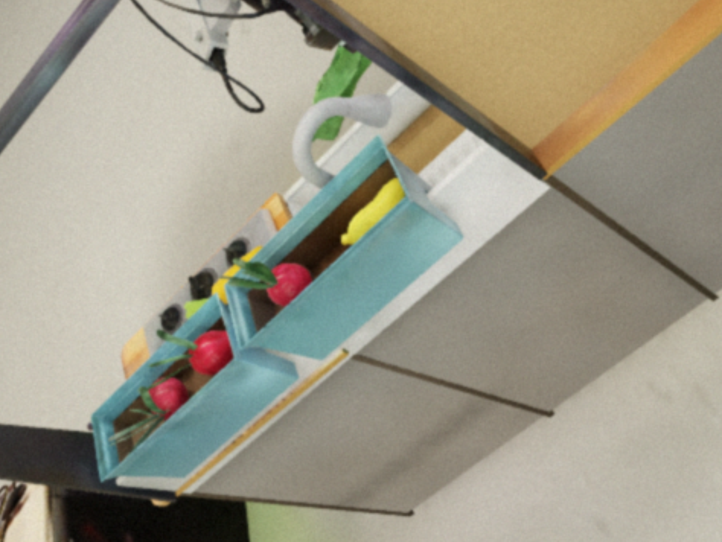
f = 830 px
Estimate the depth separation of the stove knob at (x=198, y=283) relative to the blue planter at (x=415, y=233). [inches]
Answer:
14 in
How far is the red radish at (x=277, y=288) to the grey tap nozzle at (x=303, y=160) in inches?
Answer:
6 in
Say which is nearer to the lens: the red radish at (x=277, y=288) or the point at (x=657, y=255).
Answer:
The red radish at (x=277, y=288)
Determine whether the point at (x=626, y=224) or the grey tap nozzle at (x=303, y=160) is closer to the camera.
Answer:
The grey tap nozzle at (x=303, y=160)
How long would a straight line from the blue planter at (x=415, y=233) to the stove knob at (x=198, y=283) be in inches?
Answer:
18 in
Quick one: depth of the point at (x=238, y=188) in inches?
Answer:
88 in
